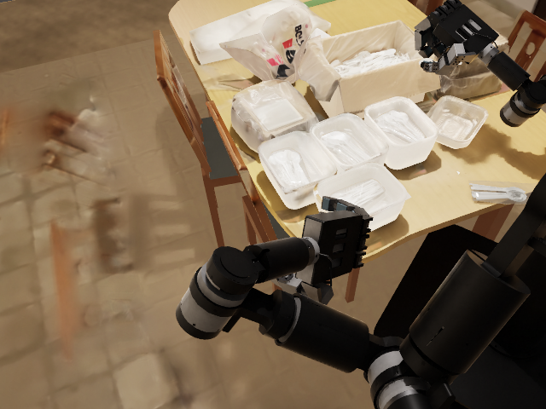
Operator: Where along the depth axis is the large cardboard box located at <363, 86>, counting from the camera (m)? No need to be exact. Digits only.
Robot: 1.3
Operator: If I'm looking through this camera, how far away is pixel <177, 83> (m)? No need to be exact. Digits only.
Robot: 1.5
Operator: Could you estimate how far the chair located at <217, 169> is from the camera (m)? No need to be exact. Digits only.
Robot: 1.6
